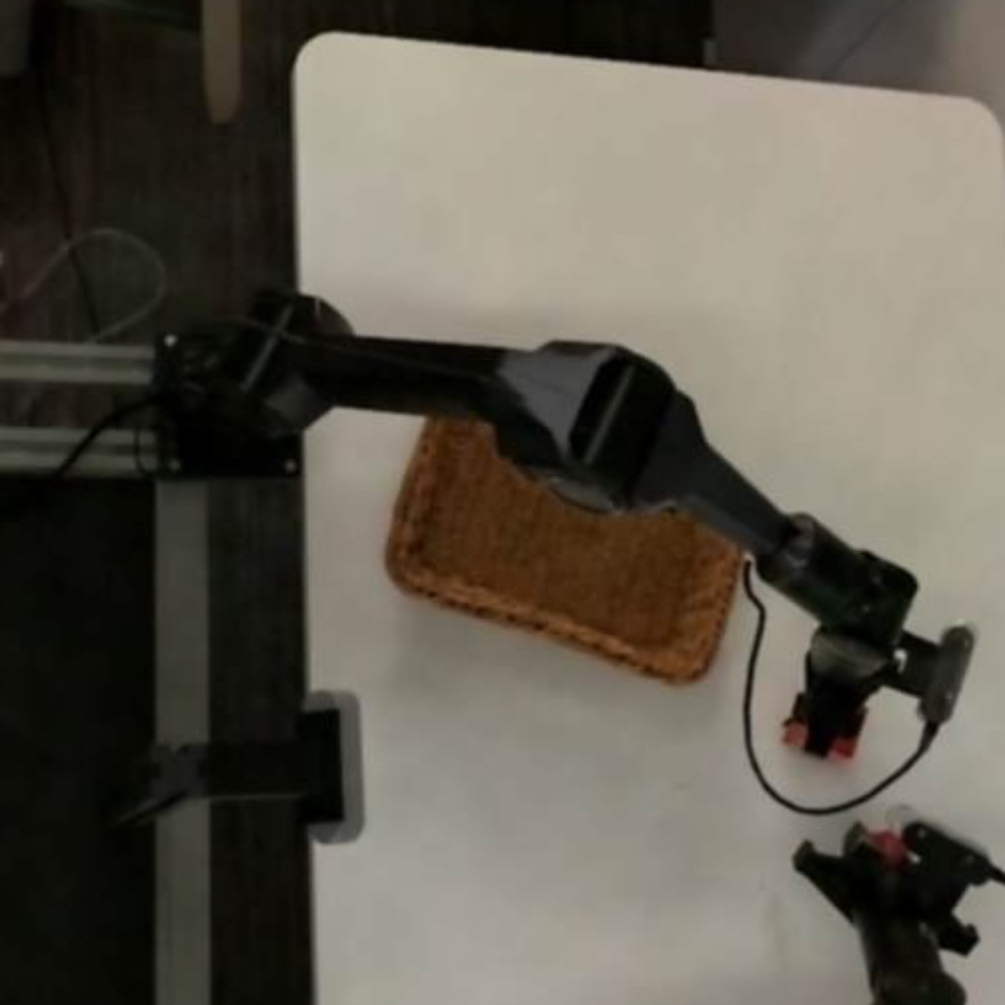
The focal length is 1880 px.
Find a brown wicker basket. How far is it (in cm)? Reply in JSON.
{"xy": [667, 661], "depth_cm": 159.5}
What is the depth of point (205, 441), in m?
1.438
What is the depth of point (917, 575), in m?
1.751
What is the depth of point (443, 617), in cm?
157.7
